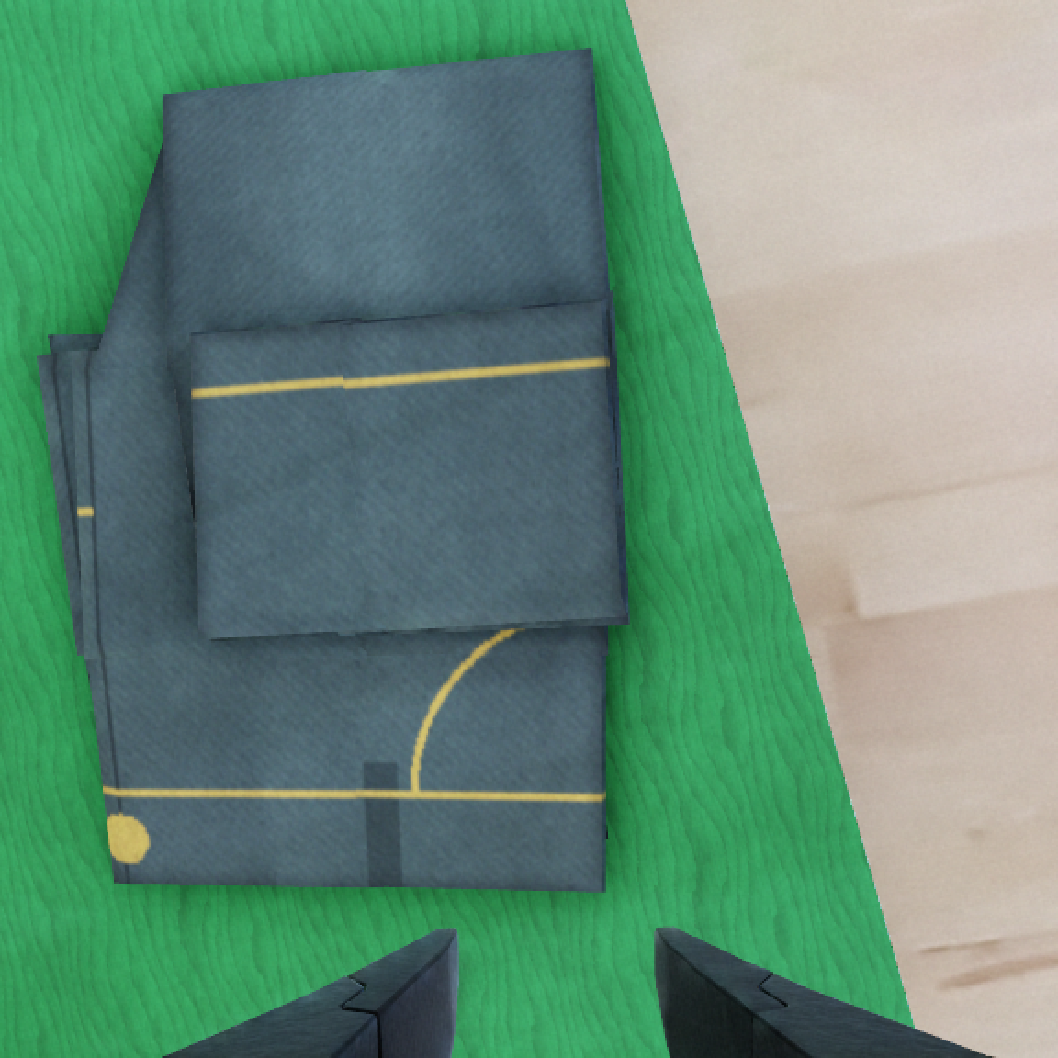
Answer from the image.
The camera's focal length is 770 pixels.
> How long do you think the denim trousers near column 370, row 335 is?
23.7 centimetres, roughly.
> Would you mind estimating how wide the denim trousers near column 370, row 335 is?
About 16.3 centimetres, judging by the image.
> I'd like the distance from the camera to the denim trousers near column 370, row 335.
The depth is 20.2 centimetres.
